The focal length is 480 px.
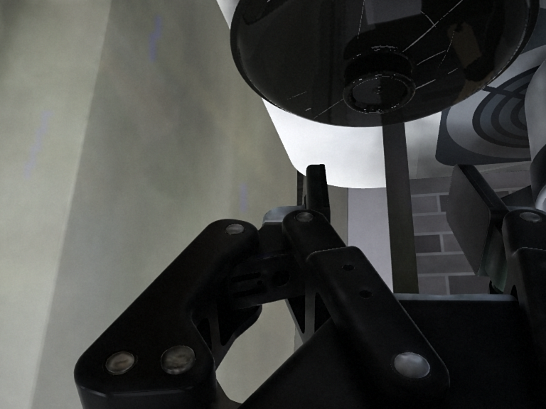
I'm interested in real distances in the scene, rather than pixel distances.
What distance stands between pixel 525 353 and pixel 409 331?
0.022 m

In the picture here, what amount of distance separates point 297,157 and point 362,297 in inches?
8.93

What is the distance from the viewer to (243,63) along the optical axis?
20.9 centimetres

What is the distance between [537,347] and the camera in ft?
0.261

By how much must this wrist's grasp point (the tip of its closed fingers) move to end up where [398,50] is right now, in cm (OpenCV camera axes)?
(0.9, -5.4, 1.6)

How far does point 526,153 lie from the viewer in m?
0.301

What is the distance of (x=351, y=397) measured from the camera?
0.078 m

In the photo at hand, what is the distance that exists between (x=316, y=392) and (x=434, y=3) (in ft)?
0.468

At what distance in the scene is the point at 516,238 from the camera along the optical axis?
0.115 meters

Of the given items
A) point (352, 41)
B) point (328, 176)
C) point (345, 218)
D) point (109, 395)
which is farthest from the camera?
point (345, 218)

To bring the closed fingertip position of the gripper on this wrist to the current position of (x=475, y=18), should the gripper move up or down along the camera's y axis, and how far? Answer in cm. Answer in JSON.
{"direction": "up", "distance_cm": 6.1}

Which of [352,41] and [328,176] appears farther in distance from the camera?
[328,176]

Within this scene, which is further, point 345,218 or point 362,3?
point 345,218

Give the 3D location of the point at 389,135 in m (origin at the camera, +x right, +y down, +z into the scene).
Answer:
(0.063, -0.038, 0.262)

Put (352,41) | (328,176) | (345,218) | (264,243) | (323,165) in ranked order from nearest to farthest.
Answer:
(264,243) < (323,165) < (352,41) < (328,176) < (345,218)

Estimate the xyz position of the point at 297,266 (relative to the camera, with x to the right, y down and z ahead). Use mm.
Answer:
(6, 16, 126)

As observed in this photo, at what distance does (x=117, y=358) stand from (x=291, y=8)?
13.6 centimetres

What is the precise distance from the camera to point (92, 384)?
7.9 centimetres

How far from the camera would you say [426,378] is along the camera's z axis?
0.073m

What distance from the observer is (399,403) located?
0.071m

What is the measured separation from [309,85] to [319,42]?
0.028 metres

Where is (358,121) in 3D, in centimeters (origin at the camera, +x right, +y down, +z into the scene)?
(4.3, -4.2, 24.1)

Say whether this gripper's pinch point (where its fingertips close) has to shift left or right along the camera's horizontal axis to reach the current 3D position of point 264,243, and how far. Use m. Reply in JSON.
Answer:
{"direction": "left", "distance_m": 0.042}

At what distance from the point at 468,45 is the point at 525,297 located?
126 millimetres

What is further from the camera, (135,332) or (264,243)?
(264,243)

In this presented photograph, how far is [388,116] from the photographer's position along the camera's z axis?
0.235m

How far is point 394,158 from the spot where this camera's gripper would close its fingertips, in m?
0.089
